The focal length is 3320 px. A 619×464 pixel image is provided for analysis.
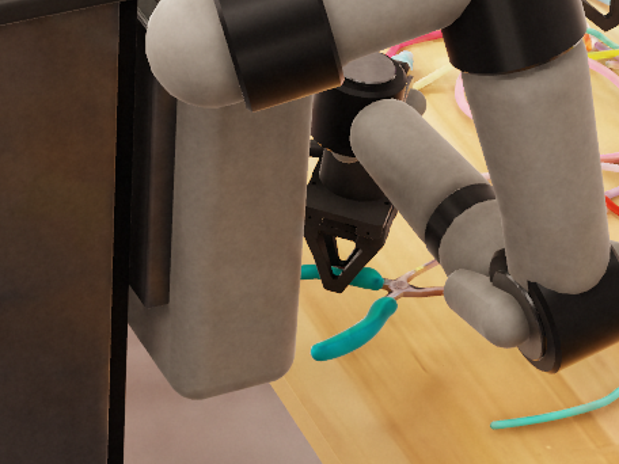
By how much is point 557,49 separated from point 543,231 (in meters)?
0.129

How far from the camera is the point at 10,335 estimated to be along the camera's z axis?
2.202 metres

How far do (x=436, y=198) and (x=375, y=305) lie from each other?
28.5 centimetres

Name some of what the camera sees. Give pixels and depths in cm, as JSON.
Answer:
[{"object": "teal handled pliers", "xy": [342, 341], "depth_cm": 248.4}]

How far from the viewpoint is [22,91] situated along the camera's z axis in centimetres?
209.0

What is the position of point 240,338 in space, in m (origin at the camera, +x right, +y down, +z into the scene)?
(-0.046, 0.072, 2.249)

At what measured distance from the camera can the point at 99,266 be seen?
2.202m

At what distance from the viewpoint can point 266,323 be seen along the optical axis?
7.387 ft

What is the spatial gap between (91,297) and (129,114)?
0.139 meters

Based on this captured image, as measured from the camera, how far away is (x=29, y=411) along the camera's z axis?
224.9 centimetres

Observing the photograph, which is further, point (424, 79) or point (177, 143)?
point (424, 79)

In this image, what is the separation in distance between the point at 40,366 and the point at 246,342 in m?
0.141

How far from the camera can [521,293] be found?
211.9 centimetres

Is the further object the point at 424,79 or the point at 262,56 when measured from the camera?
the point at 424,79

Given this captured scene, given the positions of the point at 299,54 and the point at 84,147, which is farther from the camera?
the point at 84,147

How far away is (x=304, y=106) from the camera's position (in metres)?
2.158

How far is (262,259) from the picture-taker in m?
2.216

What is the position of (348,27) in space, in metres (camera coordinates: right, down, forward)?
(0.023, -0.122, 1.988)
